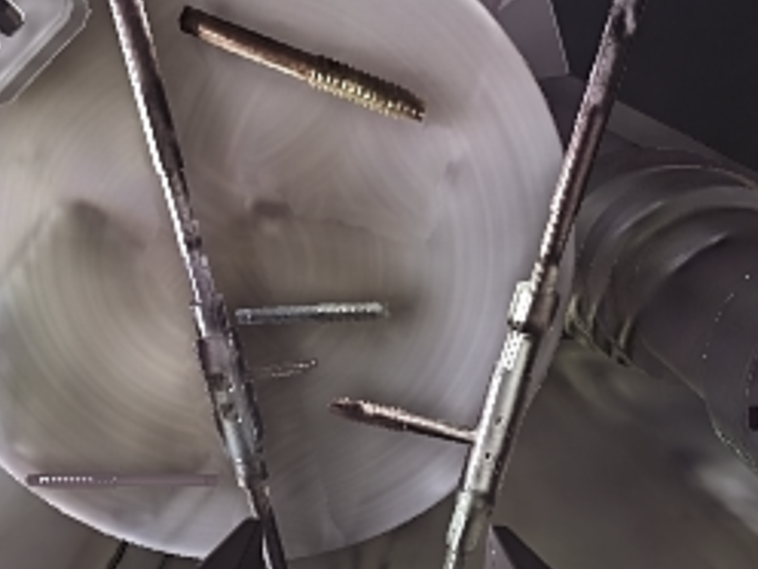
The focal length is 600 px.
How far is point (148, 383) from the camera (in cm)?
21.2
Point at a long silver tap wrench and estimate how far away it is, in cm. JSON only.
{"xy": [539, 322], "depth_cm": 18.6}
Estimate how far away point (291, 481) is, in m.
0.22
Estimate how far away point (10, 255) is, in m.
0.20
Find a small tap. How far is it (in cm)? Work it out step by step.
Position in the image: (270, 50)
Opposite edges: (180, 15), (424, 113)
Apparent size = sqrt((424 - 180)^2 + (113 - 15)^2) = 263 px
Actual size: about 7.7 cm
Depth = focal length * actual size / apparent size = 600 * 7.7 / 263 = 17.6 cm
